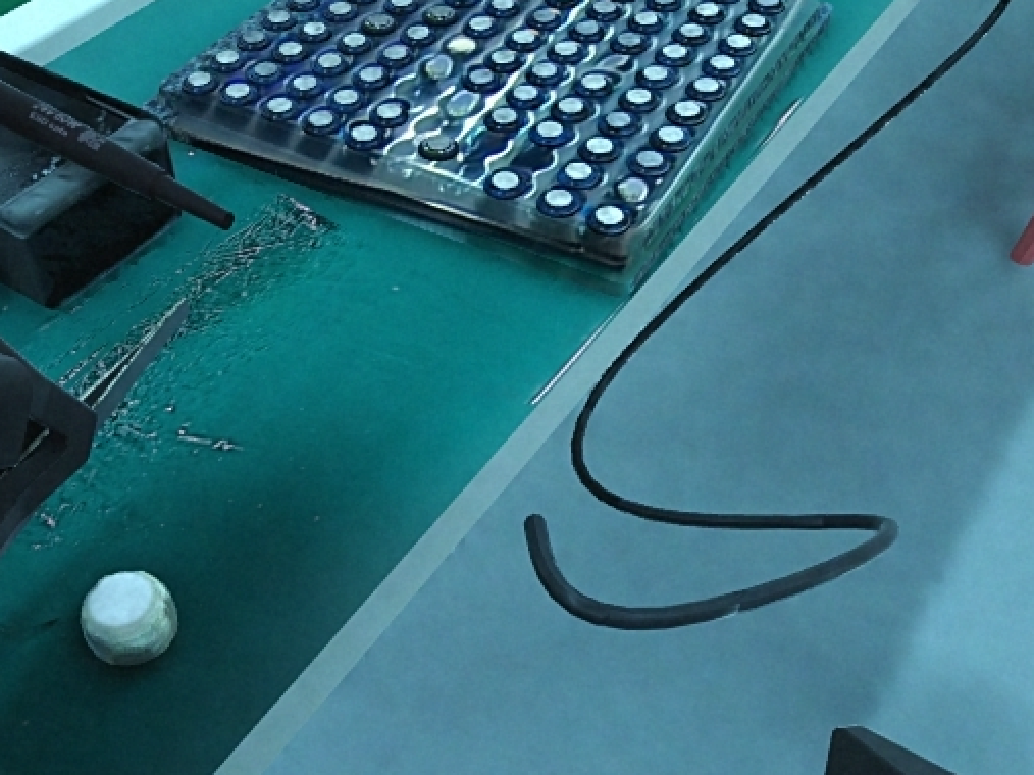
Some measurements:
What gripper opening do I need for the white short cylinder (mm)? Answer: About 25 mm.
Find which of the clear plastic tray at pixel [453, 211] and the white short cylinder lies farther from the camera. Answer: The clear plastic tray.
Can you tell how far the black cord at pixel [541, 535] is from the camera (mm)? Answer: About 245 mm.
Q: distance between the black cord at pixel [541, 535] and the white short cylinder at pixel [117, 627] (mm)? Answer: About 116 mm.
